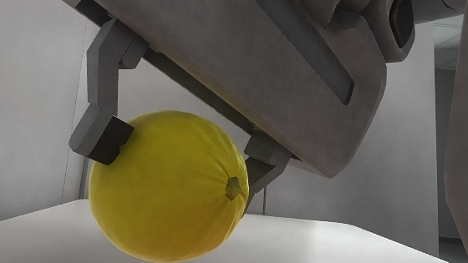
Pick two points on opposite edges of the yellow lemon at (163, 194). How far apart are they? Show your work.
True size ~ 6.0 cm
Edges: (118, 248), (220, 128)
Size in pixels = sqrt((220 - 118)**2 + (248 - 128)**2) = 157 px
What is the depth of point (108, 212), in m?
0.10
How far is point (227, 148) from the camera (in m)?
0.10
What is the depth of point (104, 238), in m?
0.33
